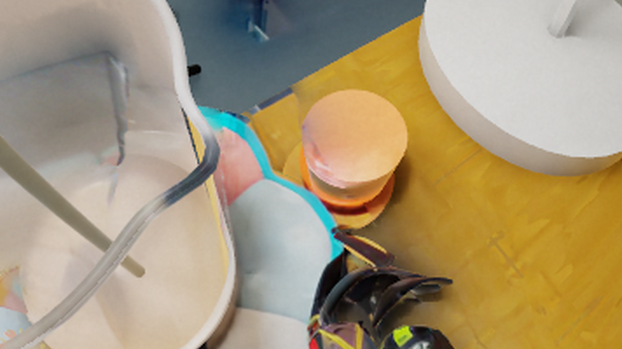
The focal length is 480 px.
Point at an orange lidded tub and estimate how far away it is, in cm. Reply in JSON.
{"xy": [350, 130], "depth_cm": 21.2}
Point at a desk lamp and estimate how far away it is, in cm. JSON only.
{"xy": [551, 60], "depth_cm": 24.8}
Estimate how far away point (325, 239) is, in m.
0.225
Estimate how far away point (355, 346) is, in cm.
18.8
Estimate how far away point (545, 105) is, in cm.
23.6
